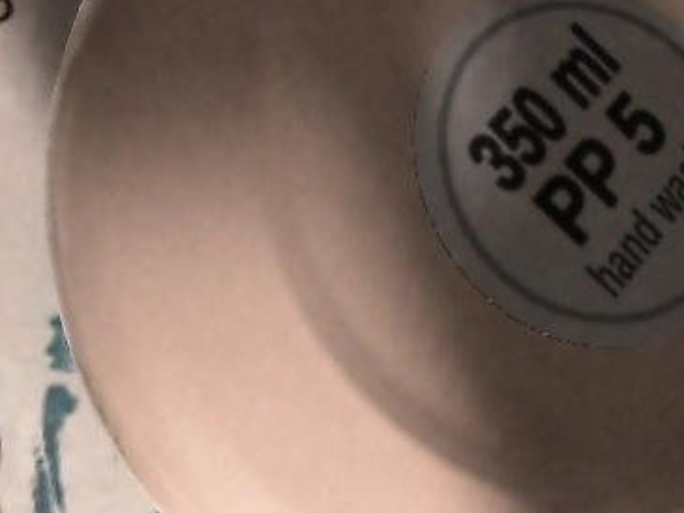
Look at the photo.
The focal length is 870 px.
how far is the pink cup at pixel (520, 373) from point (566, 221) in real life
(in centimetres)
1.2 cm
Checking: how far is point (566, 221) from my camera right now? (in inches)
2.6 in
